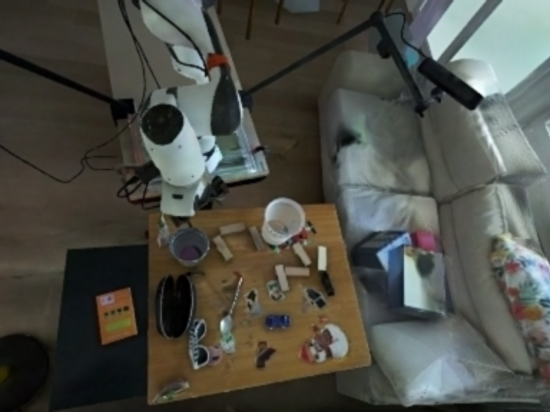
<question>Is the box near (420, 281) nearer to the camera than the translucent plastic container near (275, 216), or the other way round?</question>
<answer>The translucent plastic container is in front.</answer>
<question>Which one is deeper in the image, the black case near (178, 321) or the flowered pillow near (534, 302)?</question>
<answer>Looks like the flowered pillow.</answer>
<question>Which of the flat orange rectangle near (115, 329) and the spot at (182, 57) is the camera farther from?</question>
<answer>The flat orange rectangle near (115, 329) is farther.</answer>
